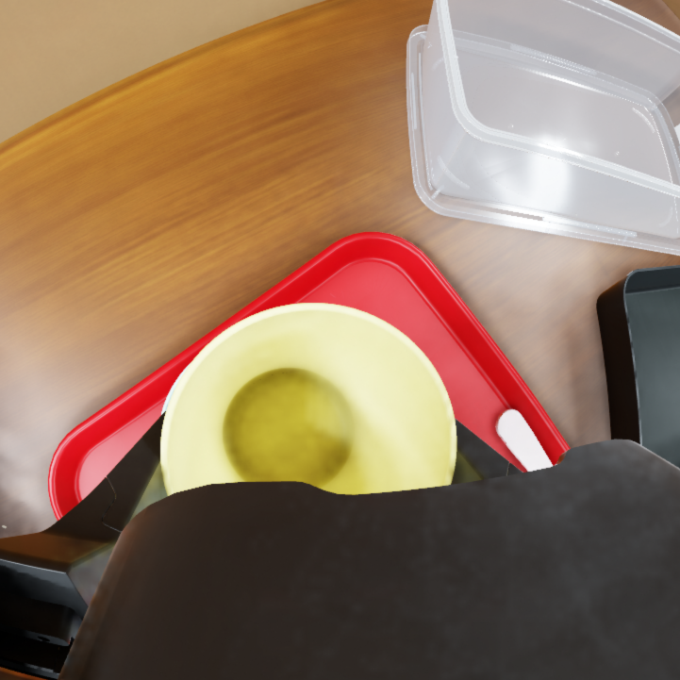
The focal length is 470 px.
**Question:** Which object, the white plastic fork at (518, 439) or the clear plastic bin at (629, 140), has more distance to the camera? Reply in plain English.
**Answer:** The clear plastic bin, I'd say.

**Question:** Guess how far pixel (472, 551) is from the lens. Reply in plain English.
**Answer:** Roughly 2 centimetres.

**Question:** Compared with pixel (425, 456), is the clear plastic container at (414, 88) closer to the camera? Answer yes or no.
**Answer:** No

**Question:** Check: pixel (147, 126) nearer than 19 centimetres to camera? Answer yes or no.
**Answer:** No

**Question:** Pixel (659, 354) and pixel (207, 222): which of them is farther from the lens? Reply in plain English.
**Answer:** The more distant is pixel (659, 354).

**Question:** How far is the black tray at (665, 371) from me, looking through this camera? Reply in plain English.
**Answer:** 36 centimetres from the camera.

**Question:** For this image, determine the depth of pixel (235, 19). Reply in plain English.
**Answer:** I'd estimate 32 centimetres.

